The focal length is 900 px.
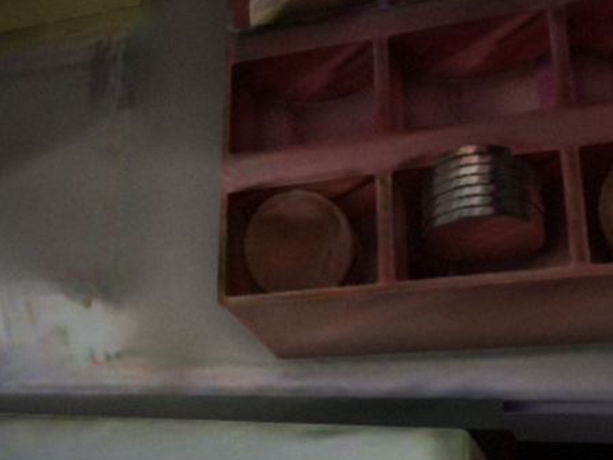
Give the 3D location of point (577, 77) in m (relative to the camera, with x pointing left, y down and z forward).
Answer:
(-0.046, -0.026, 0.155)

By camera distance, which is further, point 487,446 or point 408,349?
point 487,446

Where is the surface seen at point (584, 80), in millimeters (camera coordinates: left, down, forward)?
(-47, -25, 156)

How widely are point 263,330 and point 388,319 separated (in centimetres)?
2.2

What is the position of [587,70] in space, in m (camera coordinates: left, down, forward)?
(-0.048, -0.027, 0.157)

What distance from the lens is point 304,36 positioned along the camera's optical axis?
164mm

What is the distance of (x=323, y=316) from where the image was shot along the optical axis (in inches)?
5.83

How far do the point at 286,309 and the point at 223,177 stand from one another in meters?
0.03

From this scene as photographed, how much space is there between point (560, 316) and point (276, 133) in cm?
6.4

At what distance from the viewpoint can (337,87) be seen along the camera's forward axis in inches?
6.79

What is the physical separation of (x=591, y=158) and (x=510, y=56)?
1.19 inches

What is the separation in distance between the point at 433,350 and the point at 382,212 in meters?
0.03

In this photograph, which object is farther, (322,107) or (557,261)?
(322,107)

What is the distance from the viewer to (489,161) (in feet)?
0.46

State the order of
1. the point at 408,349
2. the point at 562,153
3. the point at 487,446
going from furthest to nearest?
the point at 487,446 > the point at 408,349 > the point at 562,153

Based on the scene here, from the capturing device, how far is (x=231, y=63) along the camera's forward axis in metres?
0.17

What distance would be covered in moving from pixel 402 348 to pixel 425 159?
0.04 m

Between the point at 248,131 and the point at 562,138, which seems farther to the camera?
the point at 248,131

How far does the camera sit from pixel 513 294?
13.6cm

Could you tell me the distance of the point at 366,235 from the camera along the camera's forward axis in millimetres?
160

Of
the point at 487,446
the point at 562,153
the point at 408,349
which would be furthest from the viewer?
the point at 487,446

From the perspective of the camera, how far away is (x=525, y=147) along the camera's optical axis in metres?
0.14

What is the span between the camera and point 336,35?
0.16 metres
